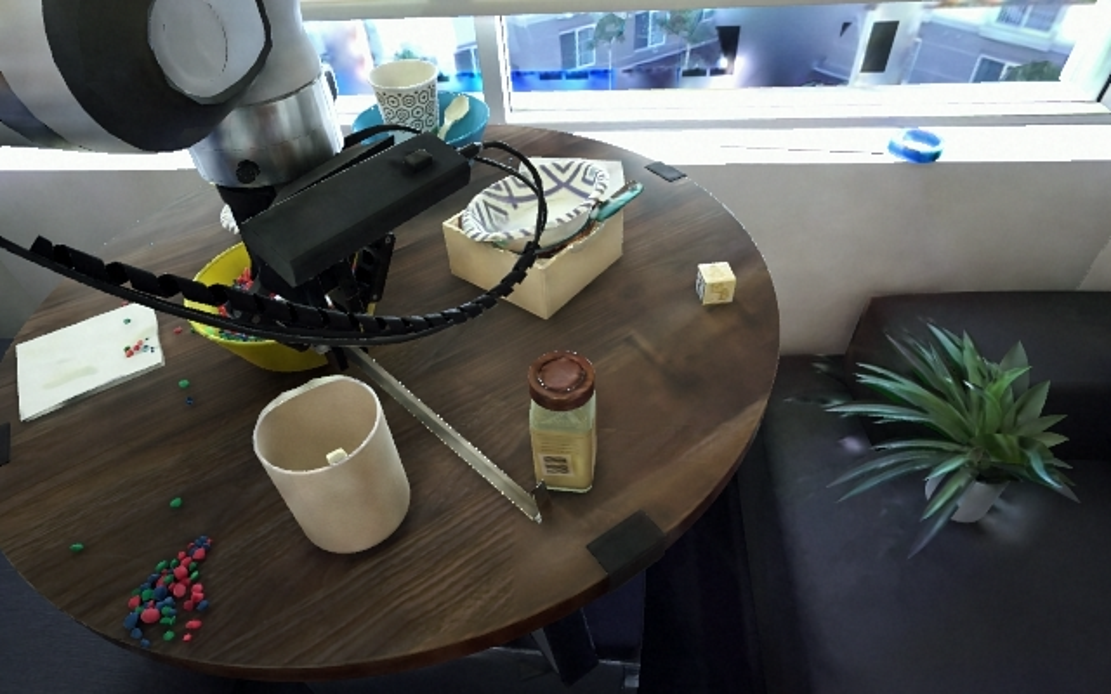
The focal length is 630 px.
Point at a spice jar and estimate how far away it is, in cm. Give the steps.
Pixel: (561, 448)
Endpoints: (531, 441), (595, 441)
Span in pixels = 595 - 531 = 64 px
Real span ≈ 4.4 cm
Distance = focal length × real span / span in pixels = 630 × 4.4 / 64 = 43.3 cm
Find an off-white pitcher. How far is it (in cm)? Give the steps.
Pixel: (292, 445)
Endpoints: (299, 387), (371, 548)
Span in pixels = √((371 - 299)² + (548 - 387)²) = 176 px
Real span ≈ 12.5 cm
Distance = focal length × real span / span in pixels = 630 × 12.5 / 176 = 44.7 cm
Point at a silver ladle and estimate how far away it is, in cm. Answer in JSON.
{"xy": [478, 462], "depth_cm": 47.1}
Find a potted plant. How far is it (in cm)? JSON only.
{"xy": [972, 403], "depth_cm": 106.9}
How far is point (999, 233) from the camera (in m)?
1.276
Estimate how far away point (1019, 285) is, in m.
1.359
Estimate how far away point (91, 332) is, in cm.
62.8
